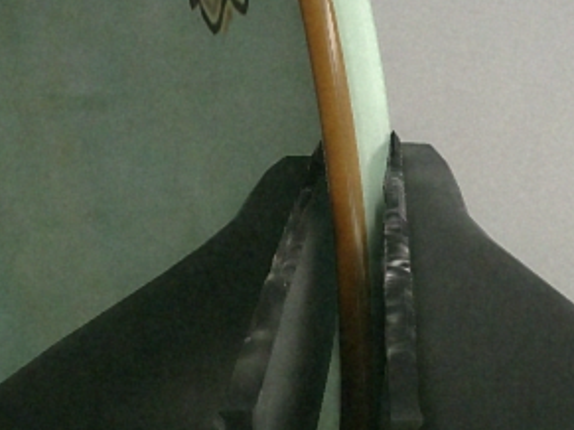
### Estimate depth: point (81,375). A rough figure will do.
5 inches

### What's the front-to-back distance from point (344,200) to point (225,56), relative to the camera? A rough figure will do.
2 inches

### What distance separates point (571,340) from the camera? A rough figure will do.
6 inches

### Compare point (361,281) with point (62,277): which one is closer to the camera?
Point (361,281)

### Guess how far point (40,308) is from the lens. A rough figure will do.
12 inches

